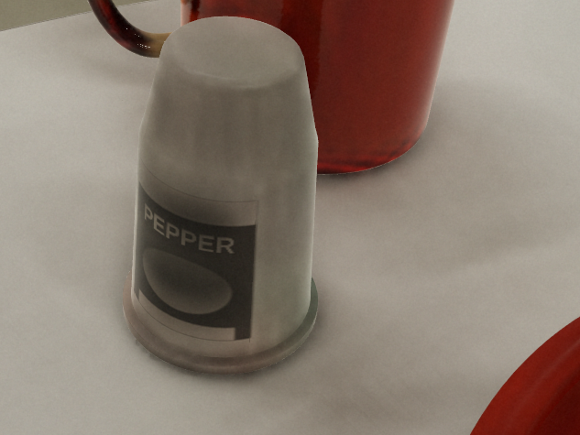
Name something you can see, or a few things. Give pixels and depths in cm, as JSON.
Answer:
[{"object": "shaker", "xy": [253, 173], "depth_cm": 18.2}]

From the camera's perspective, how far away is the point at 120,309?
225 millimetres

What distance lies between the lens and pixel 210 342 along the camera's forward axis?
0.207m

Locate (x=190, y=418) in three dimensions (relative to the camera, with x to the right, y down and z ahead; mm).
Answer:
(-22, 44, 202)

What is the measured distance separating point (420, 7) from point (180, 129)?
9.3 cm

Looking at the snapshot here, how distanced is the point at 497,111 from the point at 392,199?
65mm

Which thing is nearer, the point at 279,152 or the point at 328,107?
the point at 279,152

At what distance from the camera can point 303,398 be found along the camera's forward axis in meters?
0.208

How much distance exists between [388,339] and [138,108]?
4.56 inches

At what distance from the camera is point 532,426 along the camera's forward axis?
0.121m

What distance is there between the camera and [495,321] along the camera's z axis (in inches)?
9.13

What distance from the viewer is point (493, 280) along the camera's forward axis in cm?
24.4

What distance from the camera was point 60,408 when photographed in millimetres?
201

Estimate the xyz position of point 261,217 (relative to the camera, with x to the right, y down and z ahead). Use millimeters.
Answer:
(-6, 0, 188)

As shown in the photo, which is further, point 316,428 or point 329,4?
point 329,4

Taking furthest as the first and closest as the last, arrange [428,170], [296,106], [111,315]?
[428,170]
[111,315]
[296,106]

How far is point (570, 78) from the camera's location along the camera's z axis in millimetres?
330

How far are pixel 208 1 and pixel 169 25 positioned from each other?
85 mm
